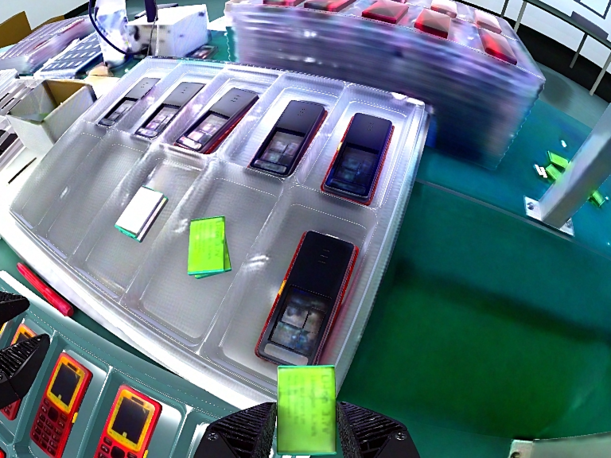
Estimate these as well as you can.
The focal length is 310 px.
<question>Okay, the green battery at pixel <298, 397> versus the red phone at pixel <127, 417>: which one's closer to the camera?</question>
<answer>The green battery</answer>
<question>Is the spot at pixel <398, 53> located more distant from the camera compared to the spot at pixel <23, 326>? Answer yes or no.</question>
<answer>Yes</answer>
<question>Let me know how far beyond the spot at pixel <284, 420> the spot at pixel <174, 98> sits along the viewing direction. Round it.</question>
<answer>Approximately 22 centimeters</answer>
